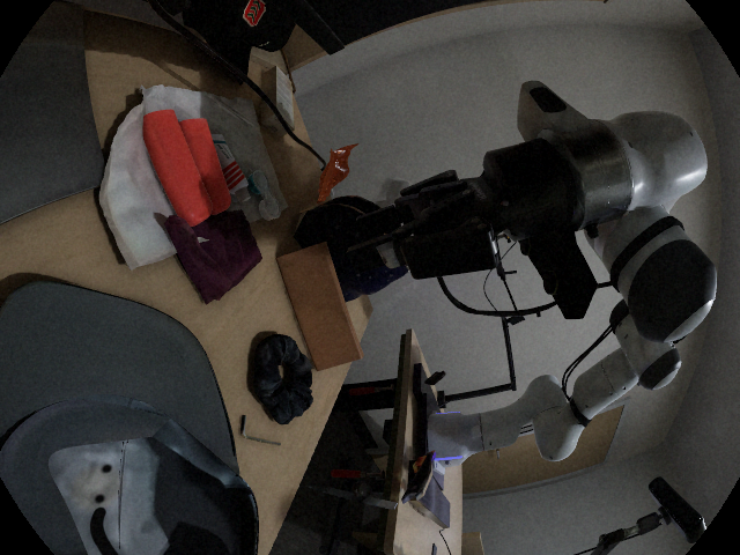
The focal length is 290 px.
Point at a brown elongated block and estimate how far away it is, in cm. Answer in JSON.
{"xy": [311, 272], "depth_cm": 35.5}
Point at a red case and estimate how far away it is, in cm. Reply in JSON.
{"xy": [168, 130], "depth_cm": 18.6}
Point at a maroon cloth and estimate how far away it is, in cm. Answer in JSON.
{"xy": [226, 263], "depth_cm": 26.1}
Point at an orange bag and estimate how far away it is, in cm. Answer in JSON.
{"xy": [334, 174], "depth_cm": 48.4}
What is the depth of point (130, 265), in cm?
15.1
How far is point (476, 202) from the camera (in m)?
0.19
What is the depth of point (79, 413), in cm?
9.5
